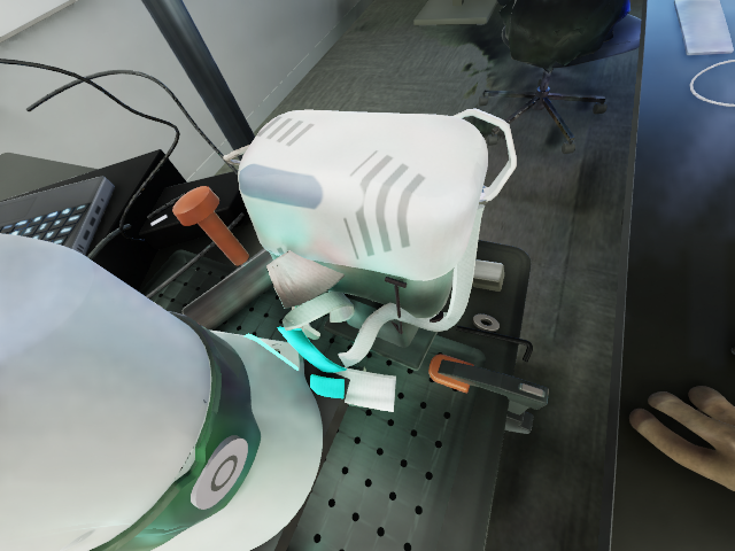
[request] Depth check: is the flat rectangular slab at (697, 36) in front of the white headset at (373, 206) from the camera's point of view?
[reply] No
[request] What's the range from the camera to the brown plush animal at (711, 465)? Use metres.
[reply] Approx. 0.319 m
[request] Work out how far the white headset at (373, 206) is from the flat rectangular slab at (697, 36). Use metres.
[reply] Approx. 1.113 m
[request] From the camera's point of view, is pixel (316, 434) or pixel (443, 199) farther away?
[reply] Pixel (316, 434)
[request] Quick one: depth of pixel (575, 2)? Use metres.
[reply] Approx. 1.159 m
